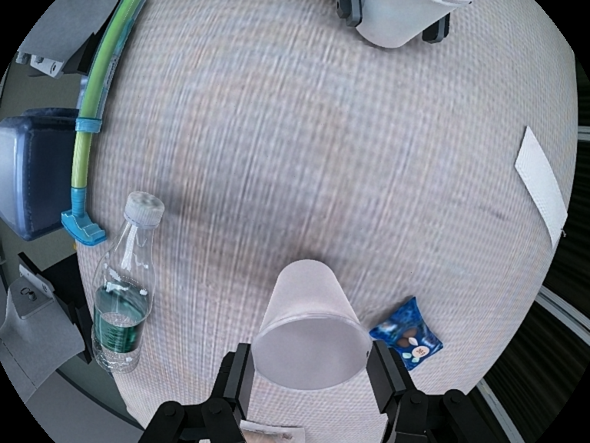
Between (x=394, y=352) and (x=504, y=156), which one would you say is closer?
(x=394, y=352)

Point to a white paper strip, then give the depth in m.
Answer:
(528, 156), 0.154 m

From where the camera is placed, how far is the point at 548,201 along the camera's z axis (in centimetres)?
16.6

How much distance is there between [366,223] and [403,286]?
0.261ft

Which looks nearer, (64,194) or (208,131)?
(208,131)

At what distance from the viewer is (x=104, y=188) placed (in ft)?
0.569

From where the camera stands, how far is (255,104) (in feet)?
0.515

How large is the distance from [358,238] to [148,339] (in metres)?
0.285

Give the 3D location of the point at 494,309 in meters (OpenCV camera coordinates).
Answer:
(0.280, 0.124, 0.211)

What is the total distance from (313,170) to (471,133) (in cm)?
16.1

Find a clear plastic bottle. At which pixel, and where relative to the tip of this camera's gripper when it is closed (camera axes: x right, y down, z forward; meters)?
(117,314), offset (-0.161, 0.007, 0.031)

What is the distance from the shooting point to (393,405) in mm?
68

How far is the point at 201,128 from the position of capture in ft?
0.530

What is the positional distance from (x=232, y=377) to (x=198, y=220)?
0.134 meters

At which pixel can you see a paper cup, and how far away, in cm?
(311, 296), 11.6 cm

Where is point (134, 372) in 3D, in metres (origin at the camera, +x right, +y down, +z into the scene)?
(-0.270, 0.255, 0.250)

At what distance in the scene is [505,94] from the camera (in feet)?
0.464

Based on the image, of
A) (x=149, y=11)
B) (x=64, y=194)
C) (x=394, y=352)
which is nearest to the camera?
(x=394, y=352)

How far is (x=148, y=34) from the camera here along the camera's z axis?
0.133m

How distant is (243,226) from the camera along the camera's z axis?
0.182m
